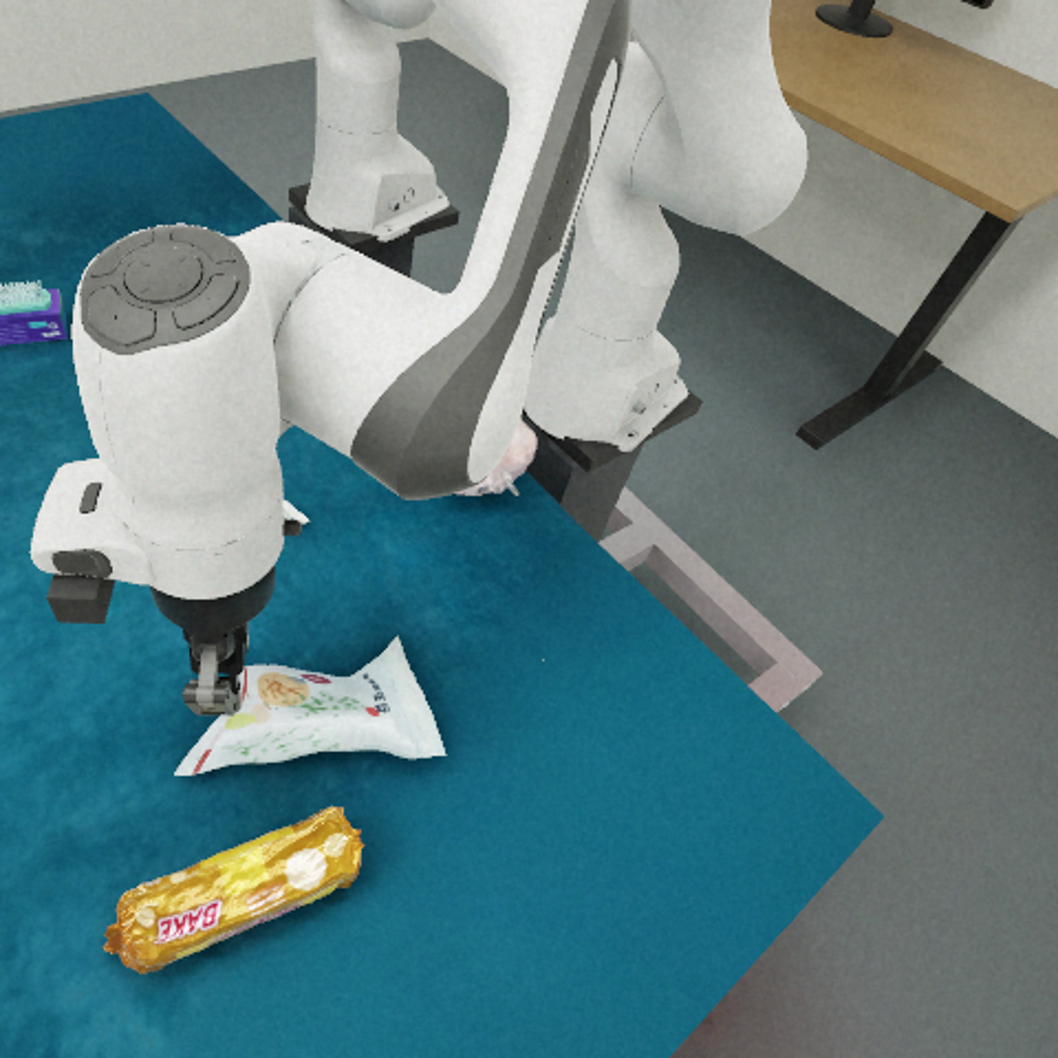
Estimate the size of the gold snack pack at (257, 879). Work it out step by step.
True size ≈ 18.8 cm
Edge pixels: (103, 947), (358, 835)
Size in the image = √((358 − 103)² + (947 − 835)²) = 279 px
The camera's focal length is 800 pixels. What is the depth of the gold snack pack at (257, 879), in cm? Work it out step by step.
Distance from the camera = focal length × true size / size in the image = 800 × 18.8 / 279 = 53.9 cm
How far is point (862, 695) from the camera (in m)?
1.650
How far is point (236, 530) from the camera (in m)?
0.400
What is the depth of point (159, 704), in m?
0.698
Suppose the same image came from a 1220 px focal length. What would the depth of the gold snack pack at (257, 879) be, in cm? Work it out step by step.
Distance from the camera = focal length × true size / size in the image = 1220 × 18.8 / 279 = 82.2 cm
